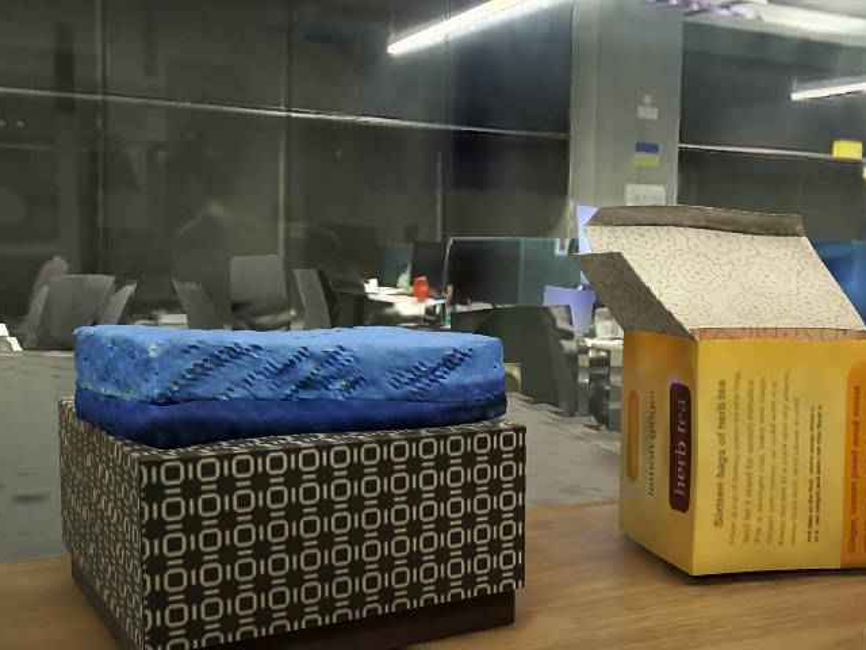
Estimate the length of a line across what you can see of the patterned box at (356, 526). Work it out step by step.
True size ≈ 14.1 cm
Edge pixels: (62, 522), (524, 529)
Size in pixels = √((524 - 62)² + (529 - 522)²) = 462 px
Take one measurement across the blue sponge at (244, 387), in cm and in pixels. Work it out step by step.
True size ≈ 12.0 cm
Edge pixels: (76, 387), (506, 387)
Size in pixels = 506 - 76 = 430 px
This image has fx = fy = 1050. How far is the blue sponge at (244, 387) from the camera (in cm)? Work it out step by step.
Distance from the camera = focal length × true size / size in pixels = 1050 × 12.0 / 430 = 29.3 cm
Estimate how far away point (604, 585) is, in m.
0.349
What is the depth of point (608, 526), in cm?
42.4
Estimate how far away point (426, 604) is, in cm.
29.0
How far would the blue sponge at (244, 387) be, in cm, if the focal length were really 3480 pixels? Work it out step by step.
Distance from the camera = focal length × true size / size in pixels = 3480 × 12.0 / 430 = 97.1 cm
